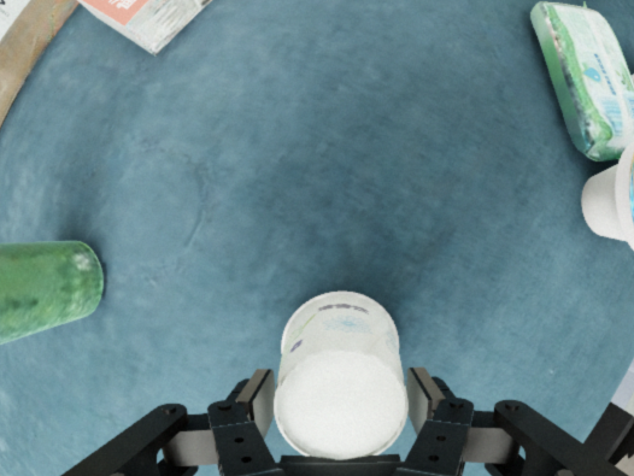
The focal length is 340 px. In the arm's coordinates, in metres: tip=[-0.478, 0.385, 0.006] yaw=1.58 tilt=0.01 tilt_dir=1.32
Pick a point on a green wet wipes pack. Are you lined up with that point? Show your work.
Green wet wipes pack: at (596, 125)
Where the gripper would land: (340, 349)
Offset right in the image ≈ 0.171 m
Offset up in the image ≈ 0.144 m
Image right, in the arm's axes = (cos(yaw), sin(yaw)) = (cos(1.58), sin(1.58)) = (-0.009, 1.000)
Image up, in the arm's axes = (-sin(yaw), cos(yaw)) = (-1.000, -0.009)
Move = offset right × image right + offset up × image up = 0.171 × (-0.009, 1.000) + 0.144 × (-1.000, -0.009) = (-0.146, 0.170) m
Target = tip + move = (-0.478, 0.385) + (-0.146, 0.170) = (-0.624, 0.555) m
Length of the move = √((-0.146)² + 0.170²) = 0.224 m
Lined up (within 0.02 m)? 0.224 ≥ 0.02, so no
